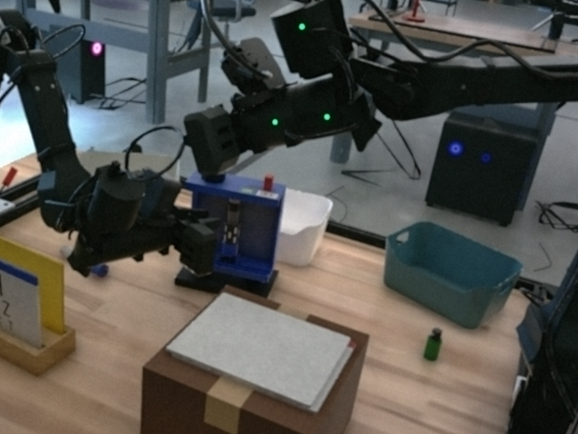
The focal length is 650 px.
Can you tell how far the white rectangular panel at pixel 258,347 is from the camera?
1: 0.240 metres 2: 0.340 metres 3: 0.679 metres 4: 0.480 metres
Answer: 3
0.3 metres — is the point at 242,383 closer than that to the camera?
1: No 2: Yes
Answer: 1
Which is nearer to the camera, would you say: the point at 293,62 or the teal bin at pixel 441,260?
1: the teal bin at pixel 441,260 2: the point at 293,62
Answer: 2
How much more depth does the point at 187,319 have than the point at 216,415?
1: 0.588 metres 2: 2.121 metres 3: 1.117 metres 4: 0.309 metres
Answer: 4
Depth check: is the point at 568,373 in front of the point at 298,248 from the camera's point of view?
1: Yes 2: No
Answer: 1
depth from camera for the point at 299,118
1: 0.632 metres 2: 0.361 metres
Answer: 1
